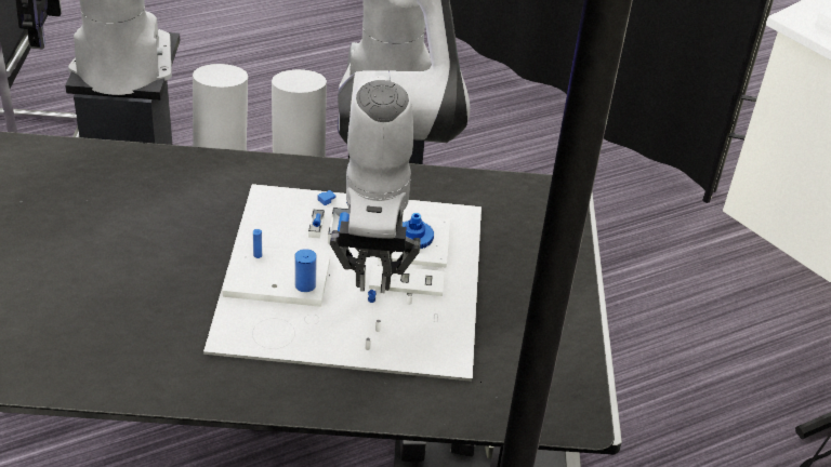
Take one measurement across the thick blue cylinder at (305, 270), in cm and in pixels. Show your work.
Actual span ≈ 6.6 cm
Endpoints: (305, 248), (305, 291)
Span in the image = 291 − 248 = 43 px
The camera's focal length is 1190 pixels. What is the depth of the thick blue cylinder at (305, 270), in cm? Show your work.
Distance from the camera = focal length × actual span ÷ span in the image = 1190 × 6.6 ÷ 43 = 182.7 cm
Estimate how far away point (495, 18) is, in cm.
360.5
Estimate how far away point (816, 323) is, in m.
2.911
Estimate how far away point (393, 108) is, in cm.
154.0
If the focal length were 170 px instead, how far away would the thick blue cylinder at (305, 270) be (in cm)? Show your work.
Distance from the camera = focal length × actual span ÷ span in the image = 170 × 6.6 ÷ 43 = 26.1 cm
